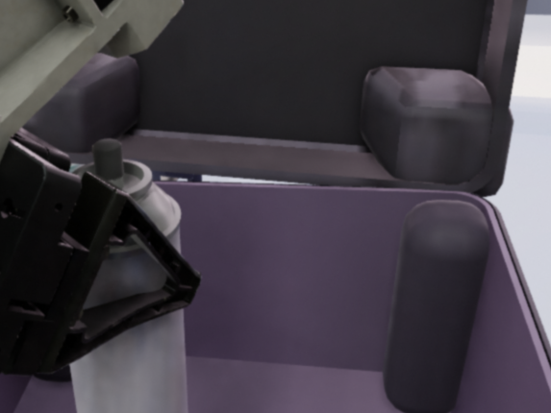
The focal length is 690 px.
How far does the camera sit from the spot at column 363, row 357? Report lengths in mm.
641mm
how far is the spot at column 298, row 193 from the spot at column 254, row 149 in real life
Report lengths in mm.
72mm
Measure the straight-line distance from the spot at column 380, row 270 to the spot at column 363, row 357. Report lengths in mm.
100mm
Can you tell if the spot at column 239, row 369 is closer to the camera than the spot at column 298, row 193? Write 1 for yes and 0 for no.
0
